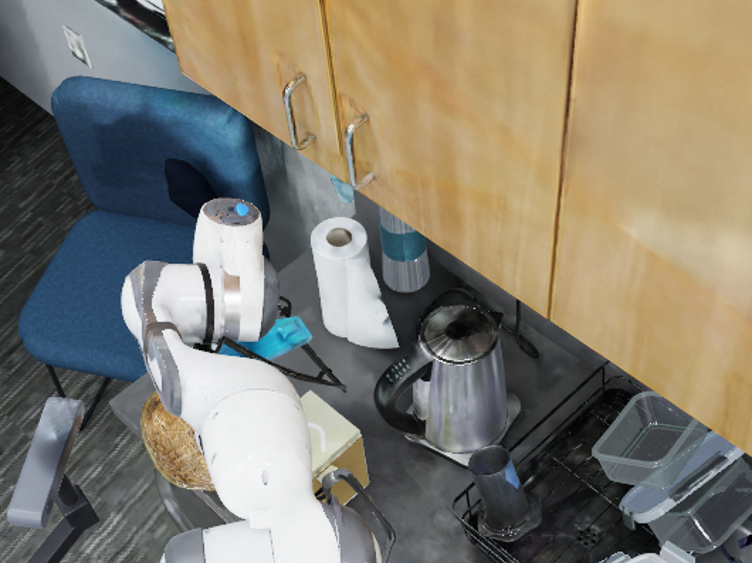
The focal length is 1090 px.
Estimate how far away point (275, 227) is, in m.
2.873
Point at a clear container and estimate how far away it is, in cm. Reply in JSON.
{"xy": [622, 451], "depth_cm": 167.3}
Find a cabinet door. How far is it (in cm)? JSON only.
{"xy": [456, 58], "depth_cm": 109.8}
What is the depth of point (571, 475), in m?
1.715
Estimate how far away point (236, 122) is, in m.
2.370
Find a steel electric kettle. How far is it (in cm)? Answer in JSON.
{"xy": [463, 359], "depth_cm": 159.5}
